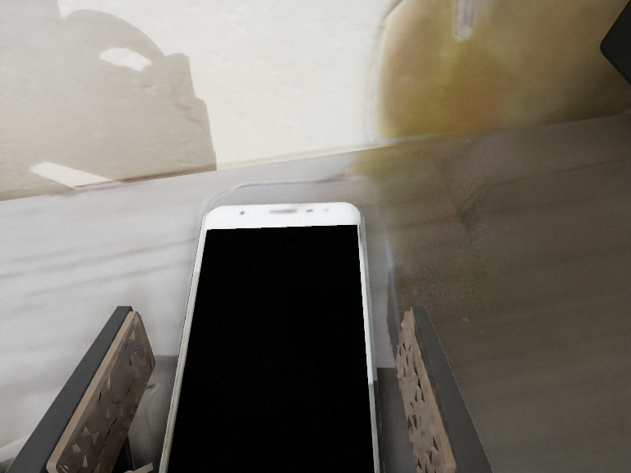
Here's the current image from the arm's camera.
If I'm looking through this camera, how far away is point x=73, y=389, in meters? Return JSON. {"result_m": 0.09}
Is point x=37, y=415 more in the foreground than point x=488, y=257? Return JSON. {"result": true}
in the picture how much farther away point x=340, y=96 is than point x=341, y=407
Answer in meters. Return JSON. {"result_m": 0.14}
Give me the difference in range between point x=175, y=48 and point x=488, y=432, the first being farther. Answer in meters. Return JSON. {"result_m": 0.08}
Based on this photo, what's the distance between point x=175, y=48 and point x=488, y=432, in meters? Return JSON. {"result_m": 0.26}
